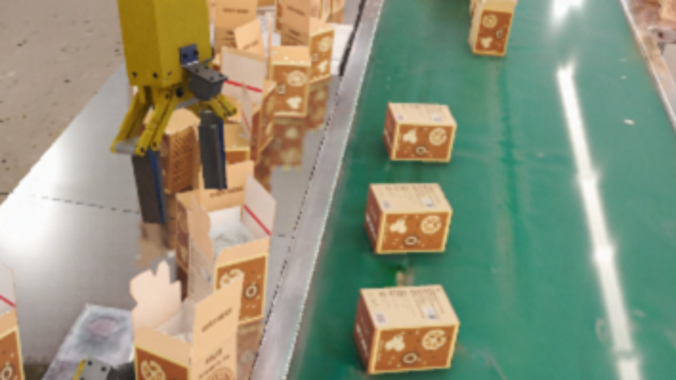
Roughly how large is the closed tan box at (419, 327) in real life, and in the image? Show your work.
Physical span ≈ 13.2 cm
Edge pixels: (353, 331), (459, 326)
Apparent span = √((459 - 353)² + (331 - 326)²) = 106 px
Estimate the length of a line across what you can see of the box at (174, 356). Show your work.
Physical span ≈ 10.1 cm
Edge pixels: (133, 354), (236, 360)
Apparent span = √((236 - 133)² + (360 - 354)²) = 103 px
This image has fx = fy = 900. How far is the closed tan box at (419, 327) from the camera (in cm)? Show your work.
Distance from the camera = focal length · physical span / apparent span = 900 · 13.2 / 106 = 112.1 cm
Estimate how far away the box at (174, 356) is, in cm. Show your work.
Distance from the camera = focal length · physical span / apparent span = 900 · 10.1 / 103 = 88.3 cm
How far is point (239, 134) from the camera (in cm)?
130.3
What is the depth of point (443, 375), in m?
1.074
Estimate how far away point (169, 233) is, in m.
1.251
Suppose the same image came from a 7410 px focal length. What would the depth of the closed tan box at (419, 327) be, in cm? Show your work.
Distance from the camera = focal length · physical span / apparent span = 7410 · 13.2 / 106 = 922.8 cm
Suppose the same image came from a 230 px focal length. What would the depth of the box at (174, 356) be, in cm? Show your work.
Distance from the camera = focal length · physical span / apparent span = 230 · 10.1 / 103 = 22.6 cm
